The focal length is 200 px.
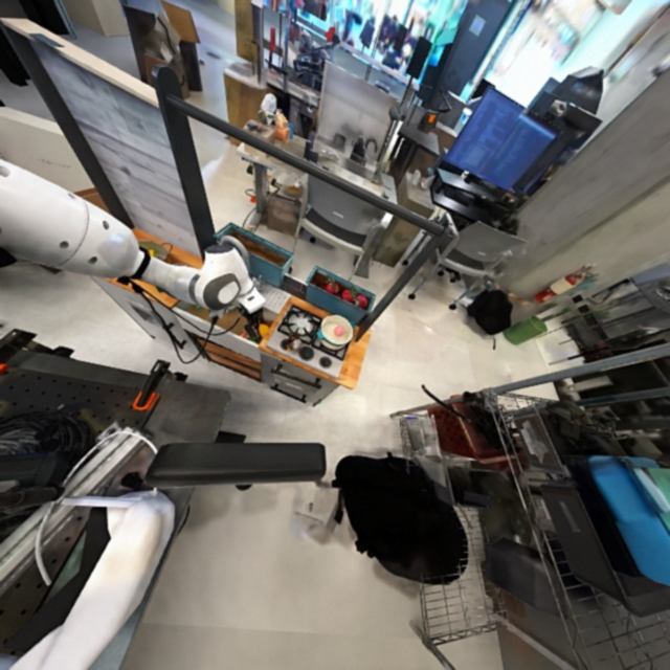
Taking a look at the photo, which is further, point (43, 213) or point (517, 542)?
point (517, 542)

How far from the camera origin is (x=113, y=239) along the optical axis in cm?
30.2

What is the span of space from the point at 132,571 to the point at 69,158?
85.59 inches

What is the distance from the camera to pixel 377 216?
1.212m

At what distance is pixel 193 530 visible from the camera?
0.848 metres

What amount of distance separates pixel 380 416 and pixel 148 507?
3.961ft

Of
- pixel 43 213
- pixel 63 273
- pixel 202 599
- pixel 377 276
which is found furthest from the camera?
pixel 377 276

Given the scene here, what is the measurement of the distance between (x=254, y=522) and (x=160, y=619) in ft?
1.209

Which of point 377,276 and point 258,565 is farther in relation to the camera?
point 377,276

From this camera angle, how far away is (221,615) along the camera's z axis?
767 mm

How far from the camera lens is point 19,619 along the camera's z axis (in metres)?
0.283

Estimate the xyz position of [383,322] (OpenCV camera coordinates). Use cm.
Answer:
(42.5, -10.5, 174.0)

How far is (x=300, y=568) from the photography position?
2.913 feet

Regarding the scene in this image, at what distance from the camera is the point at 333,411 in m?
1.253

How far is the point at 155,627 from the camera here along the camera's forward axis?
71.2 centimetres

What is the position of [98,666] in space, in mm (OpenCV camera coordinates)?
(-343, 481, 289)

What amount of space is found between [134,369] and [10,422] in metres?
0.854

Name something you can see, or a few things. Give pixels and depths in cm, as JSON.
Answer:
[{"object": "backpack", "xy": [398, 497], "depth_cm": 97.9}, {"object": "chair", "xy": [468, 252], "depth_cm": 159.9}, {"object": "white curved shell", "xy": [124, 562], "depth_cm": 28.5}]
